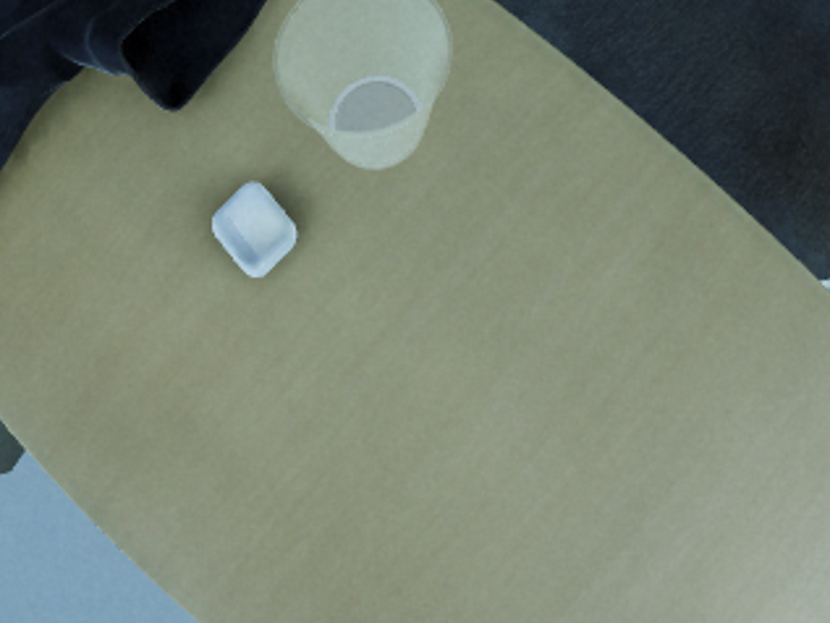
gripper aperture needed for the small white case in centimetres? Don't use digits.
Answer:
Four centimetres.
